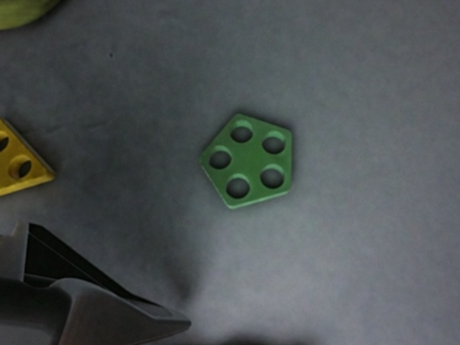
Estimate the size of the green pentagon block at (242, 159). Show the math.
True size ≈ 4.8 cm
Endpoints: (204, 170), (292, 145)
Size in the image = √((292 − 204)² + (170 − 145)²) = 91 px
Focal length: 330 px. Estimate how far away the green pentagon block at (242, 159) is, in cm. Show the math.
Distance = focal length × true size / size in the image = 330 × 4.8 / 91 = 17.4 cm
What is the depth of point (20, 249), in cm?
6.7
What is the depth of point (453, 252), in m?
0.162
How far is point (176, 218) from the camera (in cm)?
17.6
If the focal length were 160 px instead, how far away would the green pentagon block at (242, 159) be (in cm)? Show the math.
Distance = focal length × true size / size in the image = 160 × 4.8 / 91 = 8.4 cm
